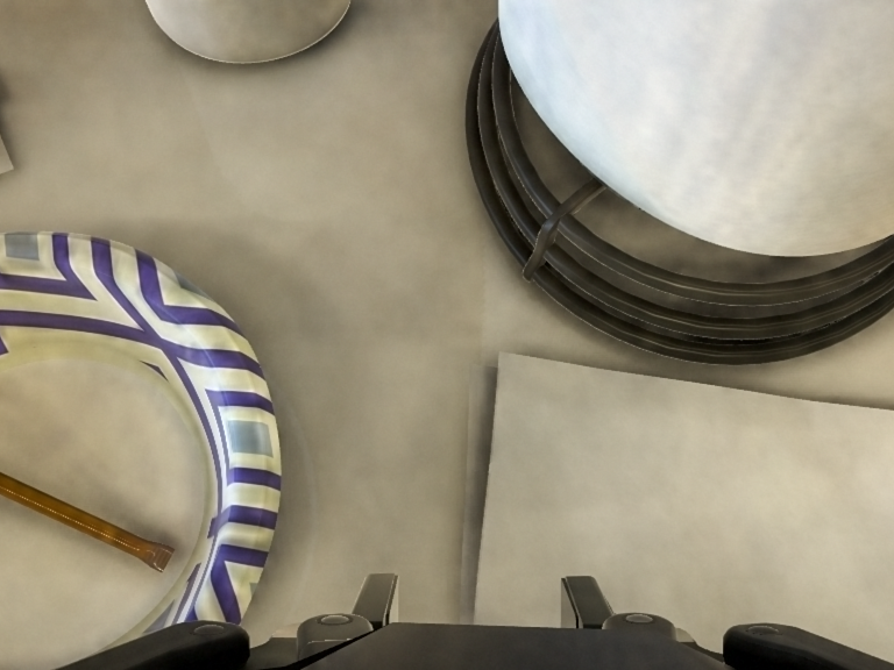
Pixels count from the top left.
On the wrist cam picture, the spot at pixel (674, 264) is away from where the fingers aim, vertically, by 9.0 cm up.
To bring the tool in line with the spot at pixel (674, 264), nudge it right.
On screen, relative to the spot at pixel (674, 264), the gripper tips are lower.
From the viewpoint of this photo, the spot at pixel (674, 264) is 28.4 cm away.
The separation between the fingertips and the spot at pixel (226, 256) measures 15.8 cm.
